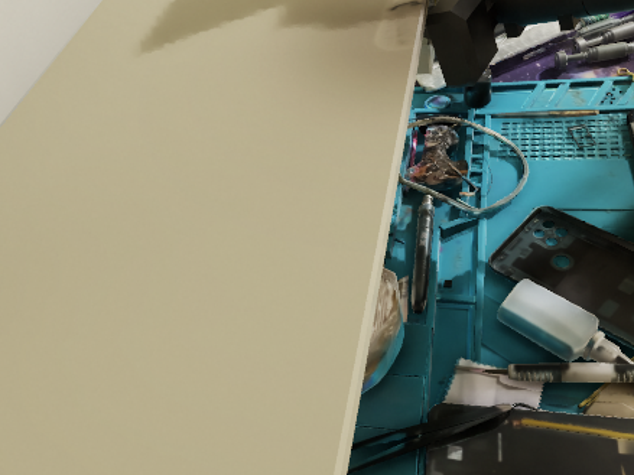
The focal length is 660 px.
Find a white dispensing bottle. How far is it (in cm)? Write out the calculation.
Location: (561, 327)
Endpoints: (534, 342), (561, 297)
Apparent size = √((561 - 534)² + (342 - 297)²) = 52 px
Real size ≈ 3.7 cm
Distance from the camera = focal length · real size / apparent size = 660 · 3.7 / 52 = 47.0 cm
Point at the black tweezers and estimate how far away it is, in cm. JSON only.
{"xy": [432, 430], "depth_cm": 41.6}
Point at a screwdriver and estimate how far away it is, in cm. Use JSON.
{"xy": [623, 374], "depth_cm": 41.8}
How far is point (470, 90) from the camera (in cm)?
64.0
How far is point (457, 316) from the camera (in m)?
0.49
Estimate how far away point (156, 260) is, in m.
0.33
